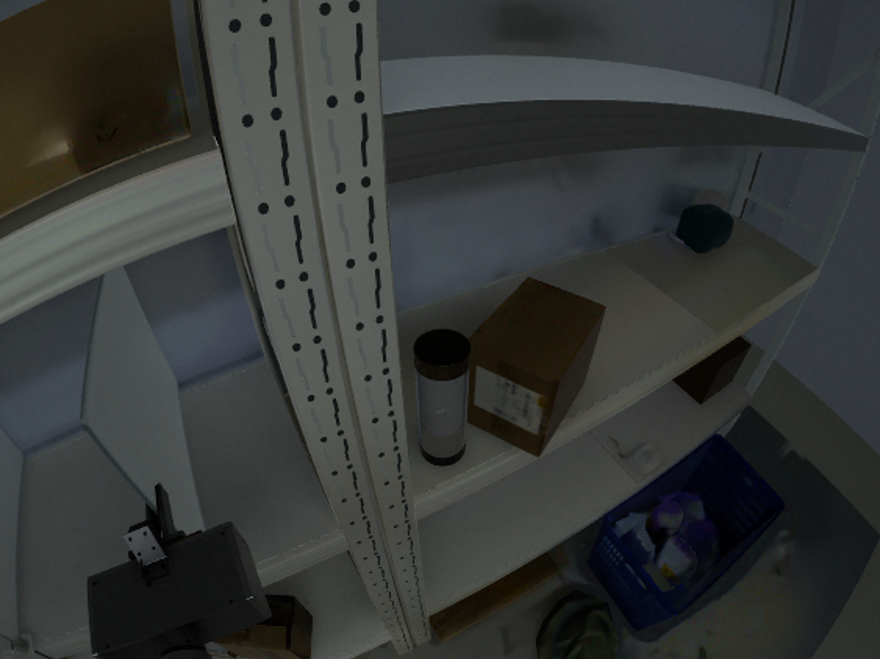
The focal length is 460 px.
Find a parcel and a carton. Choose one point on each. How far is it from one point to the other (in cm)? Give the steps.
Parcel: pixel (532, 374), depth: about 55.9 cm
Carton: pixel (107, 77), depth: about 19.9 cm
Gap in the image plane: about 38.6 cm
Depth gap = 55.9 - 19.9 = 36.0 cm
Total distance = sqrt(gap in the image plane^2 + depth gap^2) = sqrt(38.6^2 + 36.0^2) = 52.8 cm
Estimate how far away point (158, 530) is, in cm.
37.5
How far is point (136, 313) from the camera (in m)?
0.574
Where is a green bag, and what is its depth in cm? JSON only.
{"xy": [565, 651], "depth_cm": 114.3}
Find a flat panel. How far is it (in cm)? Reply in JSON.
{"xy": [118, 397], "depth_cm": 38.7}
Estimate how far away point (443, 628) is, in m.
1.209
